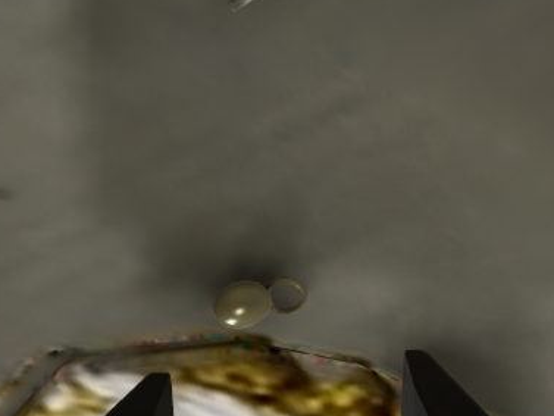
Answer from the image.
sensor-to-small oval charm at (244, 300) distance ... 19 cm
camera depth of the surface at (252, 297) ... 19 cm
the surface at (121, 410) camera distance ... 15 cm
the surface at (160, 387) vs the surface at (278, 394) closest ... The surface at (160, 387)
